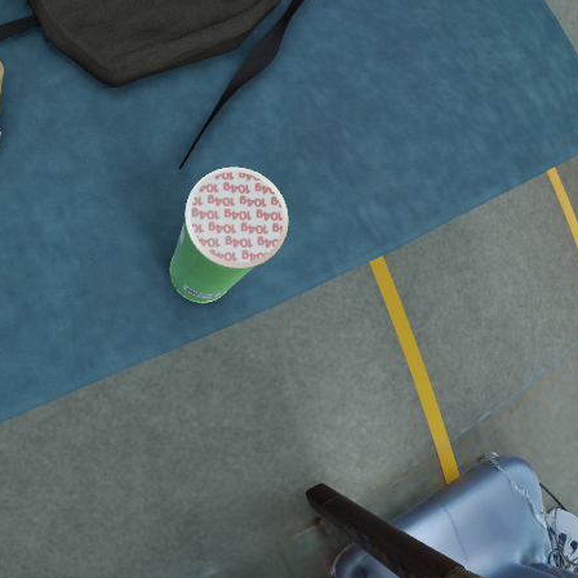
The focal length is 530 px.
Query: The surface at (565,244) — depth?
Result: The photo places the surface at (565,244) at a depth of 1.70 metres.
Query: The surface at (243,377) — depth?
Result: The photo places the surface at (243,377) at a depth of 1.32 metres.
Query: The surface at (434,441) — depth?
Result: The photo places the surface at (434,441) at a depth of 1.45 metres.
